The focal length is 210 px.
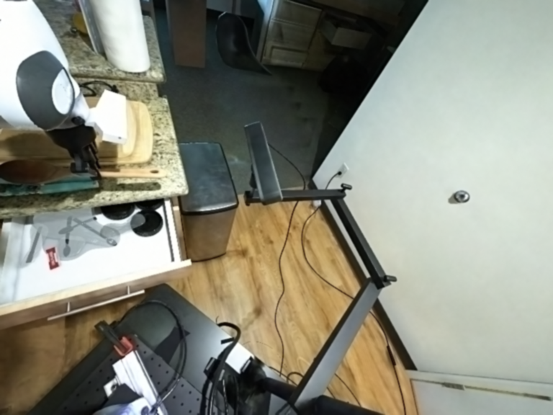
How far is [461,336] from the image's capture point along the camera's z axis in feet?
3.602

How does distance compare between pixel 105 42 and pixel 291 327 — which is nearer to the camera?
pixel 105 42

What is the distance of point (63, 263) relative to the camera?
24.35 inches

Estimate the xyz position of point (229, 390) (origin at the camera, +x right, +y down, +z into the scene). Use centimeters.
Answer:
(-12.4, 48.0, 56.4)

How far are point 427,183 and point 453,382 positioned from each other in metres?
1.090

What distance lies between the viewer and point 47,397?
475 millimetres

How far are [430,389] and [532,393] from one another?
0.526 meters

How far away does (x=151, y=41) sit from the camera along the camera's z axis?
92.8cm

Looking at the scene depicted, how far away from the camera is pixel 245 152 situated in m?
2.100

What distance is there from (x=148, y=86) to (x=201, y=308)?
46.04 inches

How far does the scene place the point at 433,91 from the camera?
1030 mm

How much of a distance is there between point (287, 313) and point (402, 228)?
896mm

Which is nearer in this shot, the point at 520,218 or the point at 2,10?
the point at 2,10

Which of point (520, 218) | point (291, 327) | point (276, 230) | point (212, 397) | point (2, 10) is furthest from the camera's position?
point (276, 230)

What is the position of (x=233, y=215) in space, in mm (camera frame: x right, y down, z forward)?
(-212, 37, 1061)

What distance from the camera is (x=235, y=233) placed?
1614 mm

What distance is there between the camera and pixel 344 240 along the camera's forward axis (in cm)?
175.9
